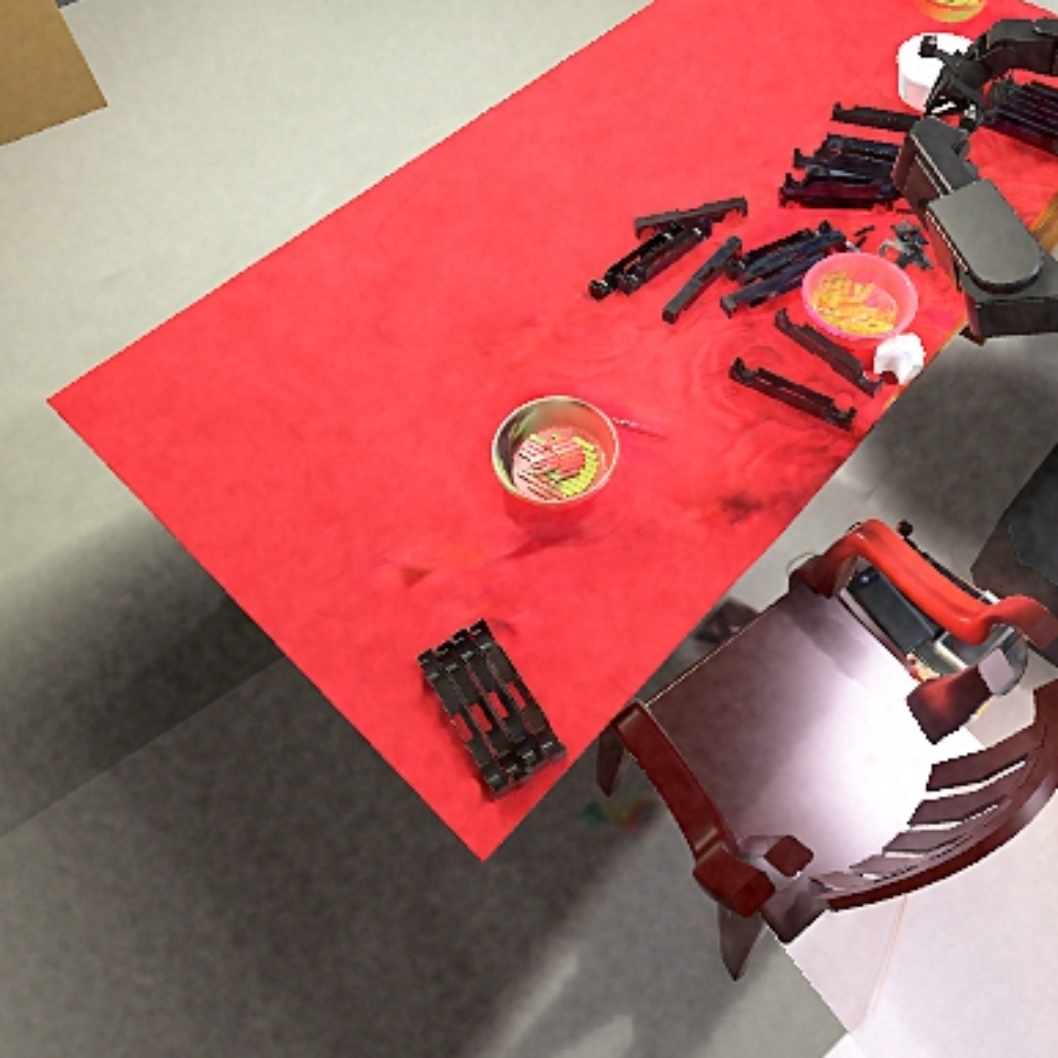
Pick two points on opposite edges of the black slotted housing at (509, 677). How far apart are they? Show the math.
Physical span ≈ 20.3 cm
Edges: (475, 622), (562, 761)
Apparent span = √((562 - 475)² + (761 - 622)²) = 164 px
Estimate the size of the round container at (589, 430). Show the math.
Physical span ≈ 16.0 cm
Edges: (514, 409), (595, 491)
Apparent span = √((595 - 514)² + (491 - 409)²) = 115 px
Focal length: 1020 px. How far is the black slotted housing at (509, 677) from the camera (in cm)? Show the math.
Depth = focal length × physical span / apparent span = 1020 × 20.3 / 164 = 126.3 cm
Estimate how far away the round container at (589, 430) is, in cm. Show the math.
Depth = focal length × physical span / apparent span = 1020 × 16.0 / 115 = 141.9 cm
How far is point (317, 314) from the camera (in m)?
1.579
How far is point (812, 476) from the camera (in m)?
1.410
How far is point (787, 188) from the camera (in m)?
1.700
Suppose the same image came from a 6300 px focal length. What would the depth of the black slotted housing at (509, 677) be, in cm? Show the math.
Depth = focal length × physical span / apparent span = 6300 × 20.3 / 164 = 779.8 cm
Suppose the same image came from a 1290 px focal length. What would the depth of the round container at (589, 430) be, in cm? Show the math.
Depth = focal length × physical span / apparent span = 1290 × 16.0 / 115 = 179.5 cm
